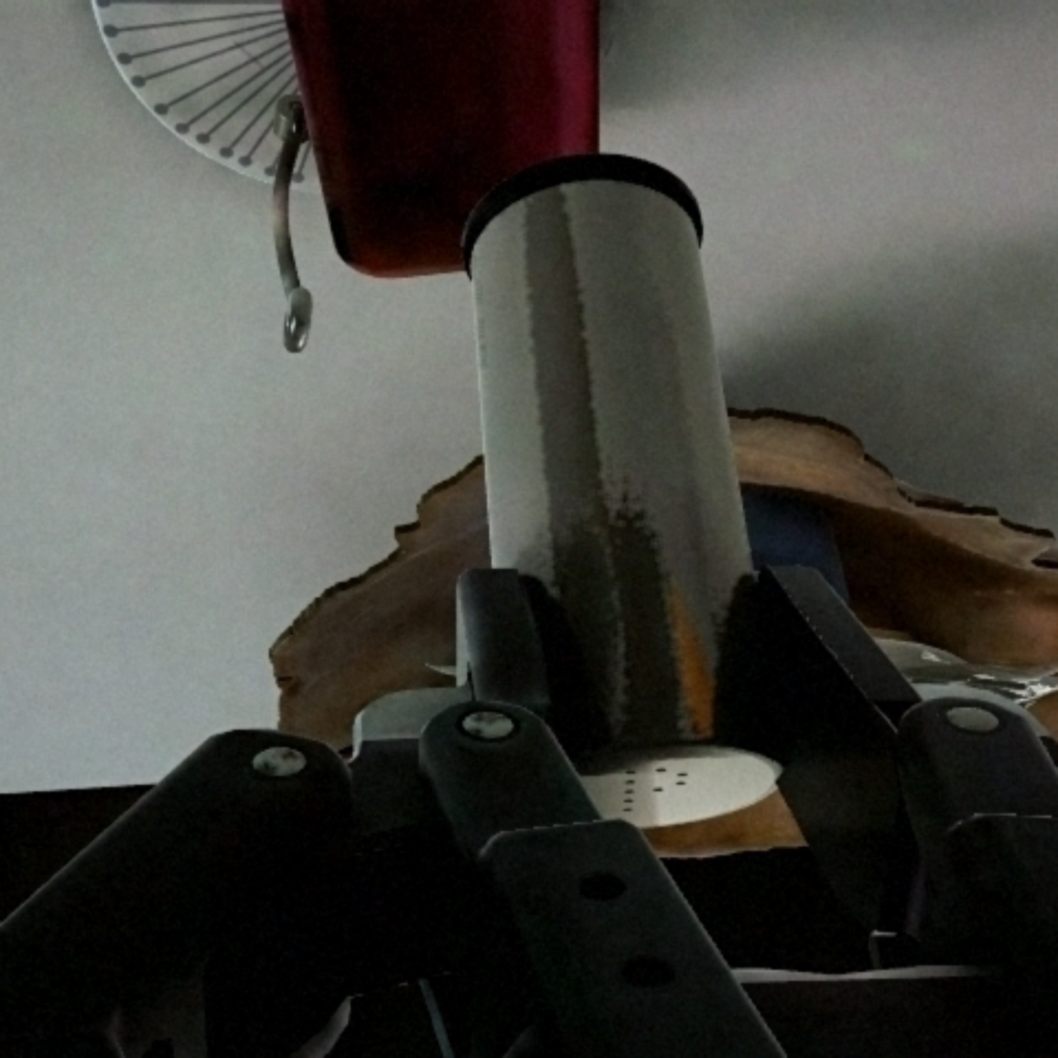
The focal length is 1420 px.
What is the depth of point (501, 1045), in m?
0.101
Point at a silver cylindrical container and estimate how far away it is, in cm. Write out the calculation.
Position in the image: (596, 333)
Edges: (560, 156), (663, 826)
Apparent size = √((663 − 560)² + (826 − 156)²) = 678 px
True size ≈ 8.7 cm
Distance = focal length × true size ÷ apparent size = 1420 × 8.7 ÷ 678 = 18.2 cm
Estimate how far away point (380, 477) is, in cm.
42.5
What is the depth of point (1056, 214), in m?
0.345
